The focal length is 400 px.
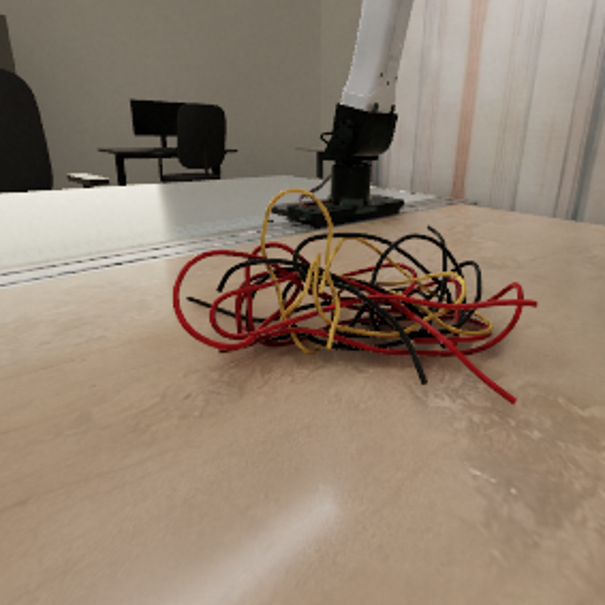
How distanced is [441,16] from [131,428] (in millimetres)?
885

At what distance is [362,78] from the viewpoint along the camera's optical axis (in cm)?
47.4

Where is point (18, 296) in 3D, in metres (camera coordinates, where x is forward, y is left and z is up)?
(0.326, 0.209, 0.017)

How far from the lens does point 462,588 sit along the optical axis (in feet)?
0.402

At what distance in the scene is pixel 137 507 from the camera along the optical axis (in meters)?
0.153

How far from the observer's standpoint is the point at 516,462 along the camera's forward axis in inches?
6.31

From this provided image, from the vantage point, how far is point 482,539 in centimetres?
13.5

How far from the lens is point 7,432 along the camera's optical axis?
19.0 centimetres

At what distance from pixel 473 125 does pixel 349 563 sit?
2.612 feet

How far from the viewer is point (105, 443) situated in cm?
18.1

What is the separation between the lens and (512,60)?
24.02 inches

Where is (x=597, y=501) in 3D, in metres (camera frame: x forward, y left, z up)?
(0.143, -0.108, -0.065)

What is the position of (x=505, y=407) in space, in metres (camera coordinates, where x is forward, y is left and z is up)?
(0.189, -0.101, -0.043)

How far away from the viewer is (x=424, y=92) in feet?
2.502
